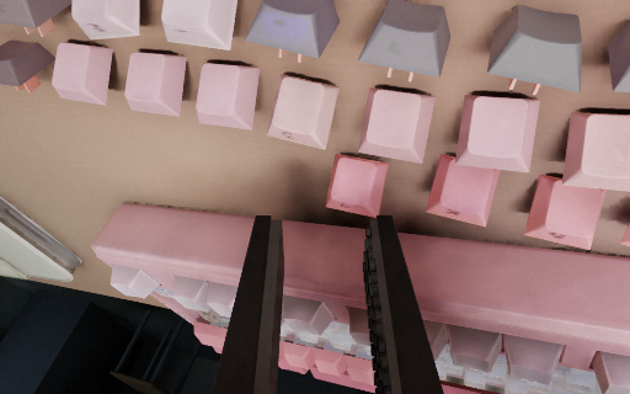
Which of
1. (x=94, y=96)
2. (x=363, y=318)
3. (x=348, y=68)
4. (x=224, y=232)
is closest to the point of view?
(x=348, y=68)

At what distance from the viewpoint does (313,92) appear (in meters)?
0.138

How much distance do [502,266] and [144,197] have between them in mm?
166

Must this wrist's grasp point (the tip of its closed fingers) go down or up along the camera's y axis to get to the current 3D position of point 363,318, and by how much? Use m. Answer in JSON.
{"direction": "down", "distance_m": 0.031}

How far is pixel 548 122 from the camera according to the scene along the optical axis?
0.130m

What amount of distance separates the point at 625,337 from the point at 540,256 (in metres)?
0.034

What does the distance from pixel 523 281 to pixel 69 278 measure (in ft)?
0.993

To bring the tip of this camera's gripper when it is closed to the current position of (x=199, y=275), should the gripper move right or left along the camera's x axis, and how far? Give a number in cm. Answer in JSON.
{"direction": "left", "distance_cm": 5.2}

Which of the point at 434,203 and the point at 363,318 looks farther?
the point at 363,318

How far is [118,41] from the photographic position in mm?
157

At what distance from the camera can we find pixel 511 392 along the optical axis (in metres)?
0.241

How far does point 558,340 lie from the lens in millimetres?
158

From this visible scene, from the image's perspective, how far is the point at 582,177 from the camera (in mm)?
120

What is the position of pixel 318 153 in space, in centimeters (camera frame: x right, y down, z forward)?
(0.1, -1.5, 17.1)

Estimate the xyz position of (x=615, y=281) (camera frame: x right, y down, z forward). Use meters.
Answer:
(0.095, 0.026, 0.155)

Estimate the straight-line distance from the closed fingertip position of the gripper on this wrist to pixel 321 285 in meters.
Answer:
0.044

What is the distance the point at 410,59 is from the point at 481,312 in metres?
0.093

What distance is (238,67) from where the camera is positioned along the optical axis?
5.59 inches

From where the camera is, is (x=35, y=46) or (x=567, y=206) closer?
(x=567, y=206)

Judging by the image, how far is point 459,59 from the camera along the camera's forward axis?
12.3cm

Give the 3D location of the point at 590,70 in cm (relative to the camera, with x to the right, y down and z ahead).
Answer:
(6.4, -2.9, 11.4)

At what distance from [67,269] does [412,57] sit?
0.313 meters

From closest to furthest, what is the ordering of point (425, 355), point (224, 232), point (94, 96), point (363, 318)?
point (425, 355), point (94, 96), point (363, 318), point (224, 232)

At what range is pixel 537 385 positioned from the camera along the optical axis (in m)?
0.215

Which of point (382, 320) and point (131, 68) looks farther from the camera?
point (131, 68)

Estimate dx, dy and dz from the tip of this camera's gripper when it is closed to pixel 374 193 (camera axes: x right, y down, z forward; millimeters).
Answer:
(17, -16, 14)

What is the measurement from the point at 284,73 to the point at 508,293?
0.330ft
